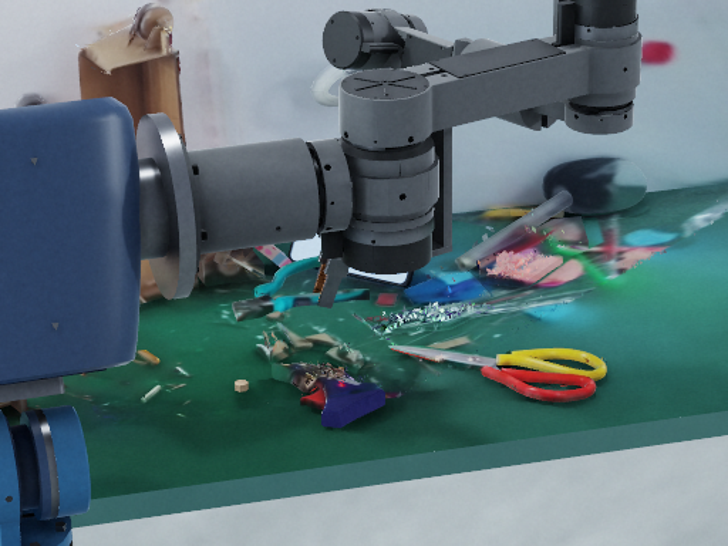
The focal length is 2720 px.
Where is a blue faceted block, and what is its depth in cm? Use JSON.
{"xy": [461, 289], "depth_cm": 319.1}
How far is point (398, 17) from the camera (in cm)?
279.0
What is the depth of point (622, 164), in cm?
340.1
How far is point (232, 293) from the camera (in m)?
3.196
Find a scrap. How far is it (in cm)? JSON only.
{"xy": [351, 357], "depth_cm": 302.1}
